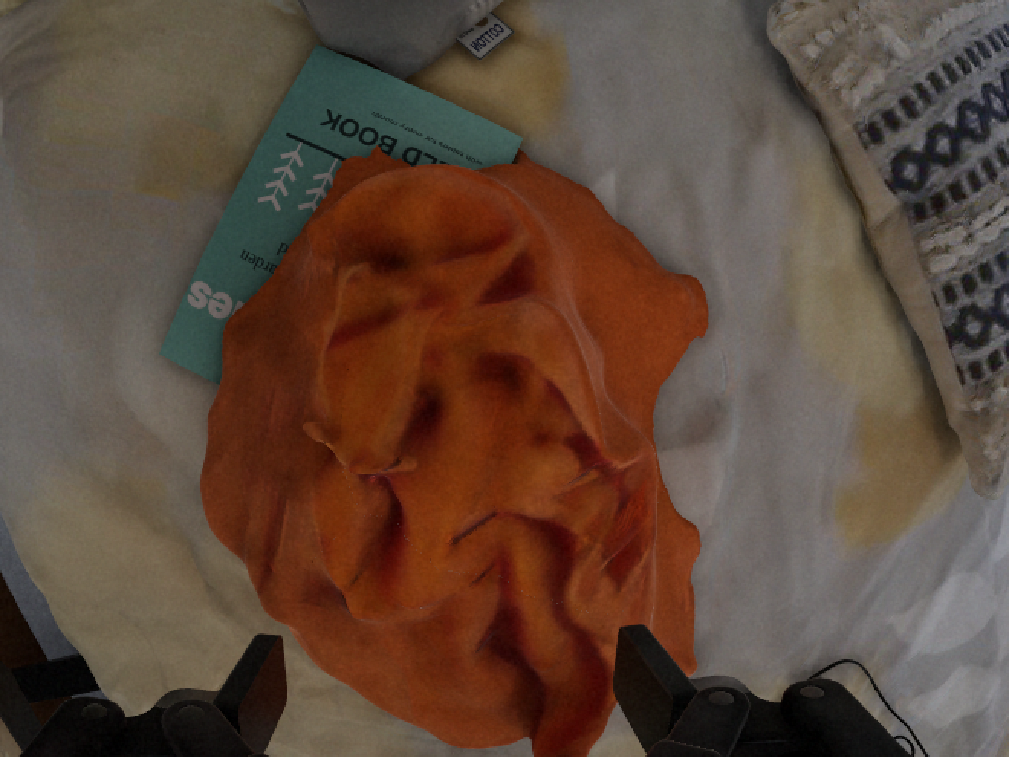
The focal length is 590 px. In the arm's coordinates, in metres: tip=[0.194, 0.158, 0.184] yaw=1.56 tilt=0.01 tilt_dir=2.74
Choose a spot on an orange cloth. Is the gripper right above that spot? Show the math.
Orange cloth: at (447, 298)
Going straight down, the gripper lands at: (441, 531)
Error right in the image ≈ 0.003 m
Error up in the image ≈ 0.106 m
Image right, in the arm's axes = (cos(yaw), sin(yaw)) = (cos(1.56), sin(1.56)) = (0.011, 1.000)
Image up, in the arm's axes = (-sin(yaw), cos(yaw)) = (-1.000, 0.011)
Move = error right × image right + error up × image up = 0.003 × (0.011, 1.000) + 0.106 × (-1.000, 0.011) = (-0.106, 0.004) m
Target = tip + move = (0.194, 0.158) + (-0.106, 0.004) = (0.088, 0.162) m
Distance to move = √((-0.106)² + 0.004²) = 0.106 m
Lined up (within 0.02 m)? 0.106 ≥ 0.02, so no
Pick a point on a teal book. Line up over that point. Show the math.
Teal book: at (373, 109)
Going straight down, the gripper lands at: (441, 531)
Error right in the image ≈ -0.042 m
Error up in the image ≈ 0.246 m
Image right, in the arm's axes = (cos(yaw), sin(yaw)) = (cos(1.56), sin(1.56)) = (0.011, 1.000)
Image up, in the arm's axes = (-sin(yaw), cos(yaw)) = (-1.000, 0.011)
Move = error right × image right + error up × image up = -0.042 × (0.011, 1.000) + 0.246 × (-1.000, 0.011) = (-0.246, -0.039) m
Target = tip + move = (0.194, 0.158) + (-0.246, -0.039) = (-0.052, 0.119) m
Distance to move = √((-0.246)² + (-0.039)²) = 0.249 m
Lined up before the move (within 0.02 m)? 0.249 ≥ 0.02, so no
